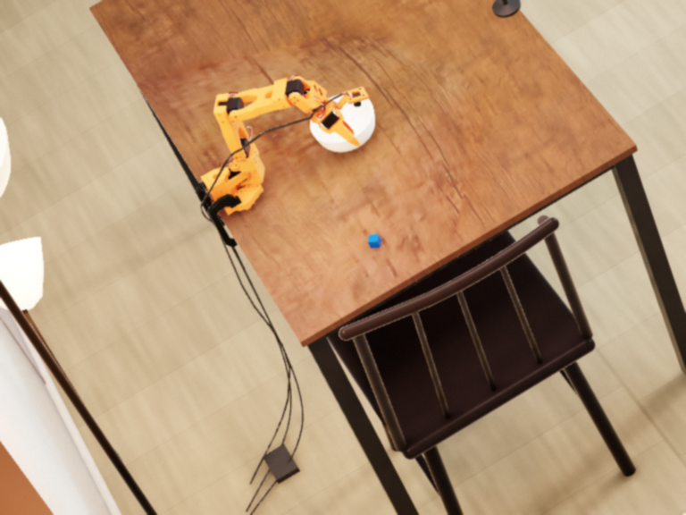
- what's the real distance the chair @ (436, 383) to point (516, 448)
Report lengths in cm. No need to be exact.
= 67
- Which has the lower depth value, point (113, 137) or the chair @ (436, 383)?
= chair @ (436, 383)
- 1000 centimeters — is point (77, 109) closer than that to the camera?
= Yes.
